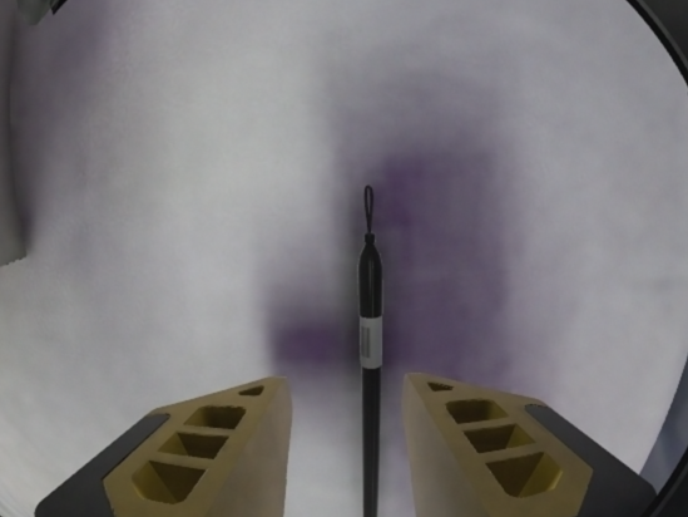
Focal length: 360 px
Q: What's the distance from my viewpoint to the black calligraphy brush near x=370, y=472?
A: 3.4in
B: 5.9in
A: B
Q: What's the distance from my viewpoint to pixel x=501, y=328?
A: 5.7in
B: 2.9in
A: A
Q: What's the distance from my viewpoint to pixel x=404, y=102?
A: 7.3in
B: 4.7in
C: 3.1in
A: B
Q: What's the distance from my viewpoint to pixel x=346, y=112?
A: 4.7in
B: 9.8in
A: A
